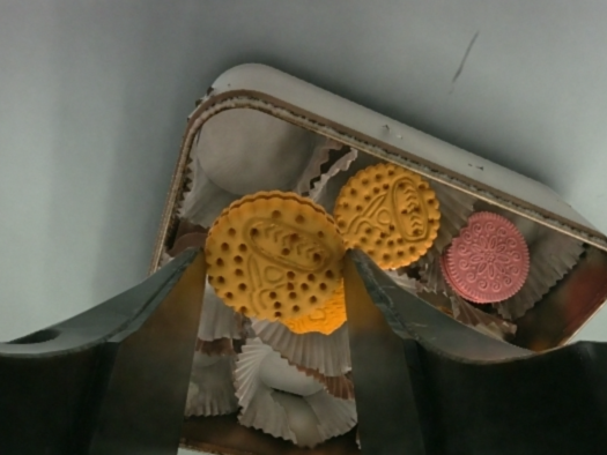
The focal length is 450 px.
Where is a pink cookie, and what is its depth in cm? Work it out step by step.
Pixel: (472, 266)
Opposite edges: (461, 296), (515, 226)
Size in pixels = sqrt((515 - 461)^2 + (296 - 226)^2) = 88 px
Real size: about 4.4 cm
Depth = focal length * real size / size in pixels = 450 * 4.4 / 88 = 22.5 cm
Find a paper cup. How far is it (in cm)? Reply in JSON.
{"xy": [256, 392], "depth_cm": 29.0}
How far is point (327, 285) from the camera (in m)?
0.155
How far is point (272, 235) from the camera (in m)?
0.143
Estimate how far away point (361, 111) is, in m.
0.189
